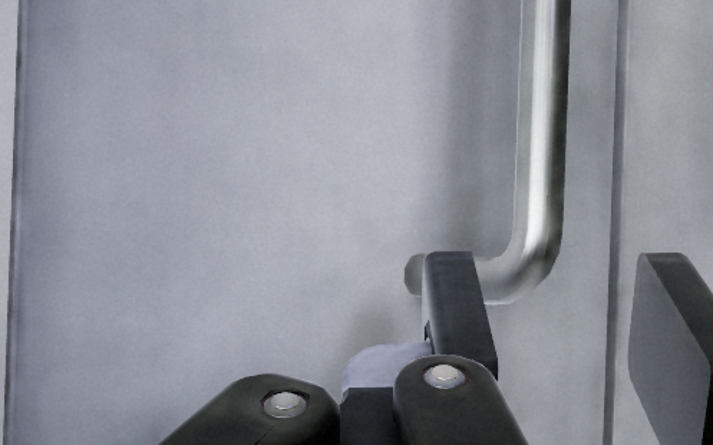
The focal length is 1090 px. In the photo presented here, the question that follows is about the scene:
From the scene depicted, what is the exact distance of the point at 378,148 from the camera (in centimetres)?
18.8

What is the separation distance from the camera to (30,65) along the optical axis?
0.463 ft

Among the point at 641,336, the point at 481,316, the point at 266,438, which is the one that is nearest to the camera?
the point at 266,438

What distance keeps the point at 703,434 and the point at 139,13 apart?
0.094 meters

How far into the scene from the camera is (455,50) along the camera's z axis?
0.201 metres

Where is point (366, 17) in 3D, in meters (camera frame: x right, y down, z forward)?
(0.002, -0.035, 0.185)

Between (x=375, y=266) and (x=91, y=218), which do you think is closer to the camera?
(x=91, y=218)

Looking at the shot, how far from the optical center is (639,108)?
24.6 cm

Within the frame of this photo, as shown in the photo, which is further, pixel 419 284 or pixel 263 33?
pixel 419 284

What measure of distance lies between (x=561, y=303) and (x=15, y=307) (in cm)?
12.4

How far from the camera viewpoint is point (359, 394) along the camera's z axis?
0.433 ft

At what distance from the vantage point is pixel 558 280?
22.7cm

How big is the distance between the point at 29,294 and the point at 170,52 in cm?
4.0

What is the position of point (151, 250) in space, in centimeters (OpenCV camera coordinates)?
(-2.9, 0.4, 15.5)

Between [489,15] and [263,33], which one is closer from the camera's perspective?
[263,33]

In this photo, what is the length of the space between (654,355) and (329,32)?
0.072 metres

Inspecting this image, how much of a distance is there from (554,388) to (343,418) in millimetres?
110

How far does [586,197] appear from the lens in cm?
23.3

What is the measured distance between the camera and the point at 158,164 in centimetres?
15.6

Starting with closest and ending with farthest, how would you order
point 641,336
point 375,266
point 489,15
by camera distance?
point 641,336 < point 375,266 < point 489,15

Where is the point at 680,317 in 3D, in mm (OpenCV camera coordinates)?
(43, 13, 145)

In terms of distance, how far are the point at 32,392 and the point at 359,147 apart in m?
0.069

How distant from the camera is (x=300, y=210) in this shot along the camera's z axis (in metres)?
0.175
